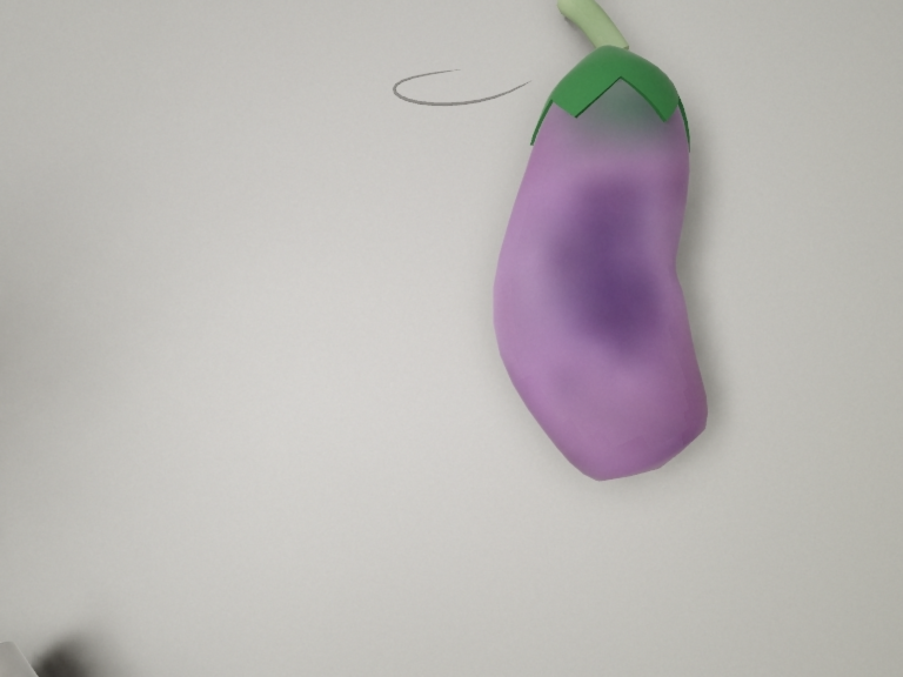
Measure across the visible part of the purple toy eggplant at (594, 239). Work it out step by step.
True size ~ 3.7 cm
Edges: (501, 246), (680, 234)
Apparent size = sqrt((680 - 501)**2 + (246 - 234)**2) = 179 px
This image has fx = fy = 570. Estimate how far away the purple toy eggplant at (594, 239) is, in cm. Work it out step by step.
Distance from the camera = focal length * true size / apparent size = 570 * 3.7 / 179 = 11.8 cm
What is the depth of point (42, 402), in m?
0.155
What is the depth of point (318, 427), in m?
0.146
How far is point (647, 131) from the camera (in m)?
0.115
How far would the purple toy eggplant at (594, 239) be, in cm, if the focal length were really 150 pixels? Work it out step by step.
Distance from the camera = focal length * true size / apparent size = 150 * 3.7 / 179 = 3.1 cm
